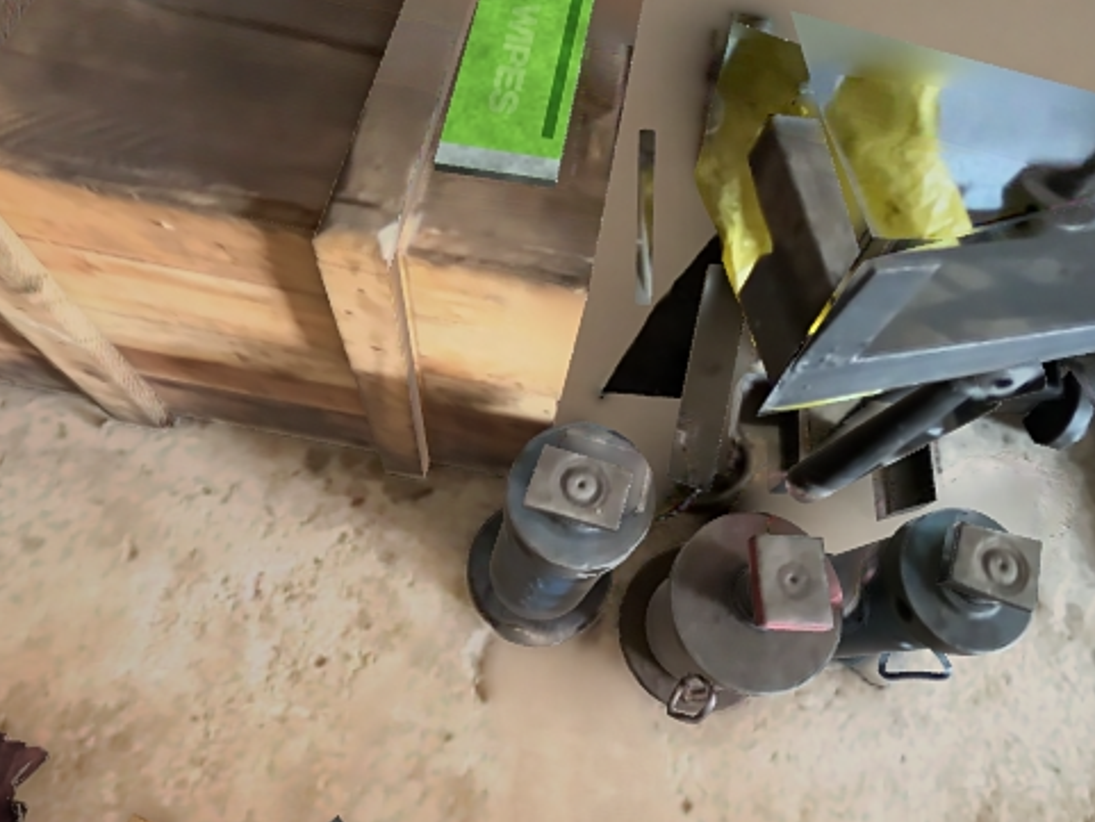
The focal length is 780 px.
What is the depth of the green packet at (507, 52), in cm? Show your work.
Real span ≈ 7.5 cm
Opposite edges: (466, 44), (580, 68)
Apparent span = √((580 − 466)² + (68 − 44)²) = 116 px
Depth = focal length × real span ÷ apparent span = 780 × 7.5 ÷ 116 = 50.4 cm
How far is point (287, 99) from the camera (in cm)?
47.4
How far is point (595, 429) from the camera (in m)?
0.605
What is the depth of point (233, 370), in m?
0.638
